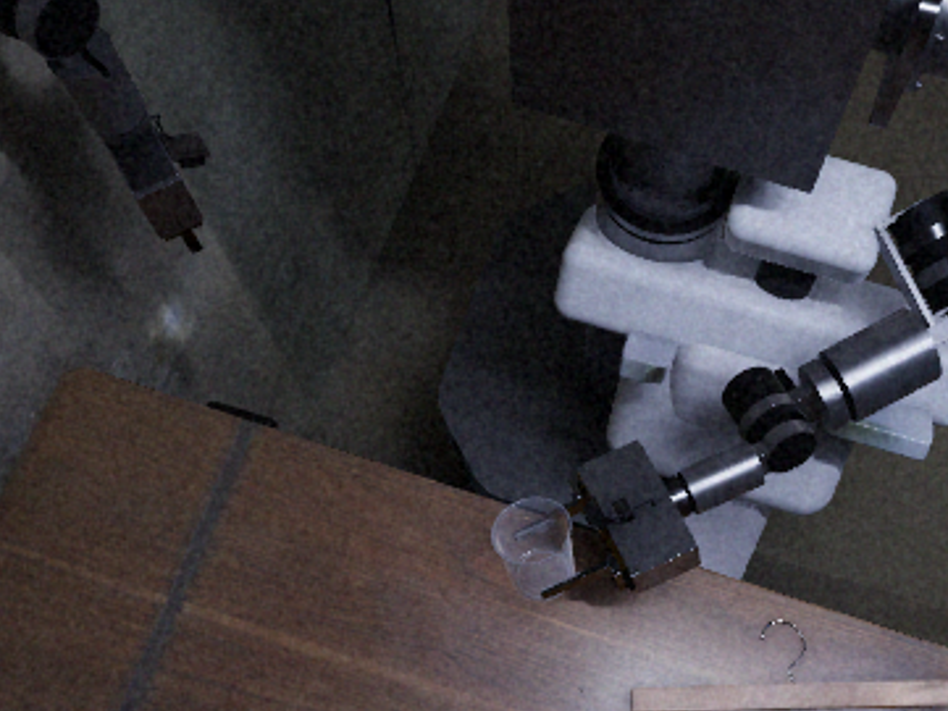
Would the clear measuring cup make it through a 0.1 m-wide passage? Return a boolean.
True

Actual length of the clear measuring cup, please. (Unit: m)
0.11 m.

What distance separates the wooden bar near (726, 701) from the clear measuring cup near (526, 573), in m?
0.27 m.

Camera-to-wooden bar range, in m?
1.29 m.

